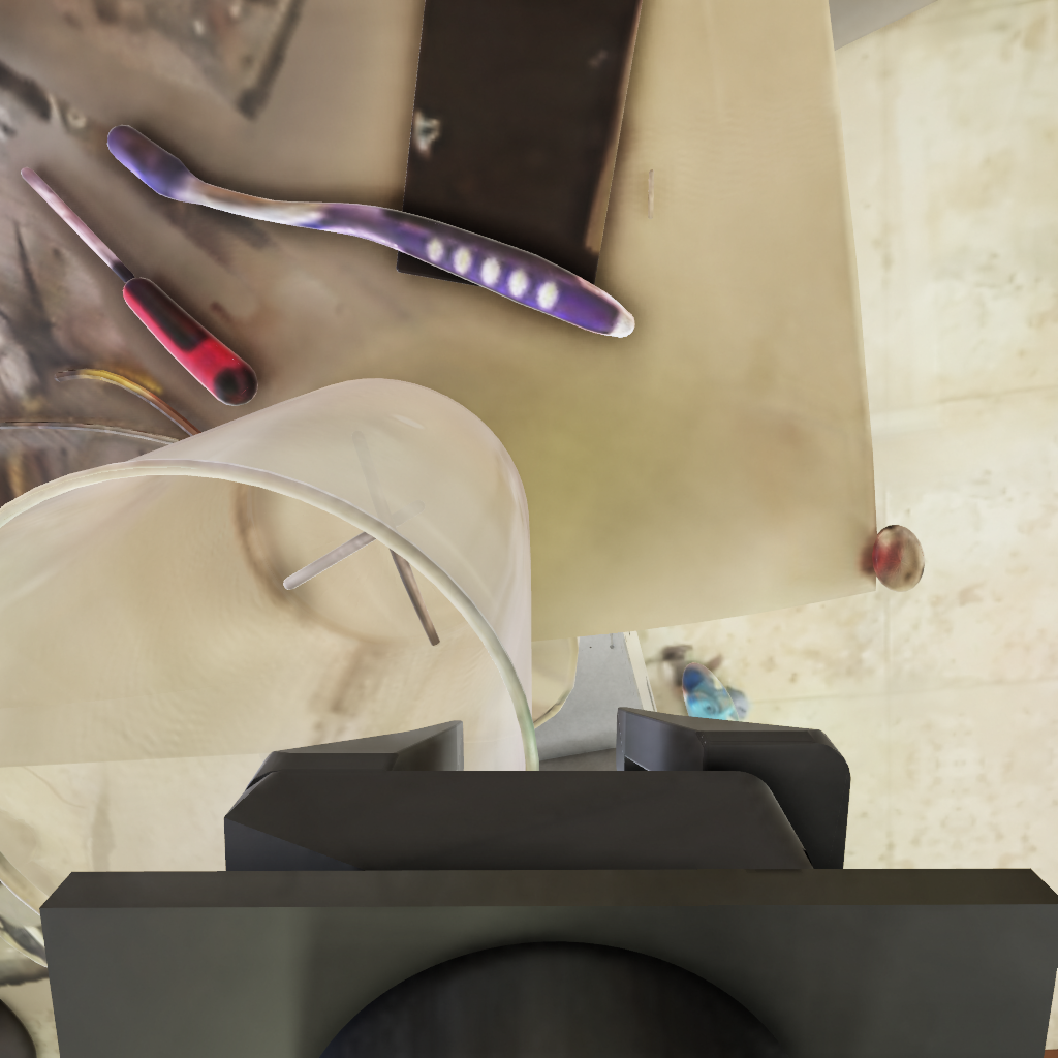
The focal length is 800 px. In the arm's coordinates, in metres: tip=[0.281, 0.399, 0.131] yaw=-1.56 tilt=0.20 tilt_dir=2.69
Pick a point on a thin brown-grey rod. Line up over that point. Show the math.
Thin brown-grey rod: pixel (402, 569)
Where the gripper would land: (568, 516)
Gap right in the picture: about -0.067 m
Gap up in the picture: about -0.020 m
Picture right, in the arm's axes = (cos(yaw), sin(yaw)) = (cos(-1.56), sin(-1.56)) = (0.011, -1.000)
Picture up, in the arm's axes = (-sin(yaw), cos(yaw)) = (1.000, 0.011)
Move = gap right * picture right + gap up * picture up = -0.067 * (0.011, -1.000) + (-0.020) * (1.000, 0.011) = (-0.021, 0.067) m
New position = tip + move = (0.281, 0.399) + (-0.021, 0.067) = (0.260, 0.466) m
Distance to move = sqrt((-0.021)^2 + 0.067^2) = 0.070 m
Lined up before the move (within 0.02 m)? 0.070 >= 0.02, so no
